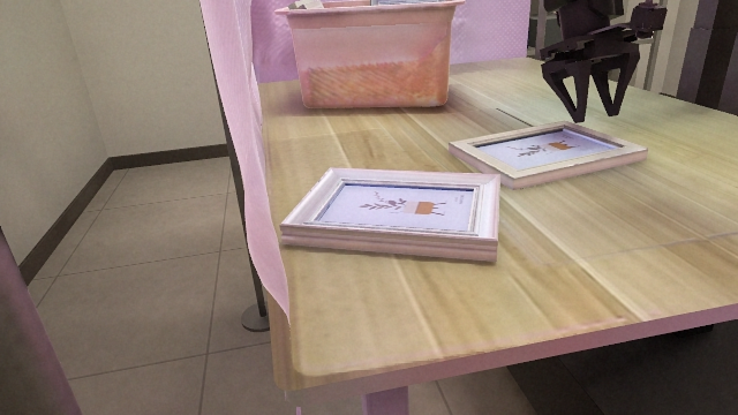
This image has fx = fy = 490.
**How far away does the pink storage bin at 401,66 sit from the point where this was shot? Use centimetres. Roughly is fine.**
85 cm

**So which is further, the spot at pixel 505,67 or the spot at pixel 263,323?**
The spot at pixel 263,323

**From where this photo was taken, how far away is the spot at pixel 295,241? Use centimetres. Roughly is fine.**
45 cm

**Estimate the camera's range to the spot at pixel 547,140. Use centimetres. Roughly is fine.**
65 cm

**The spot at pixel 660,352 — depth? Use centimetres. Roughly is fine.**
97 cm

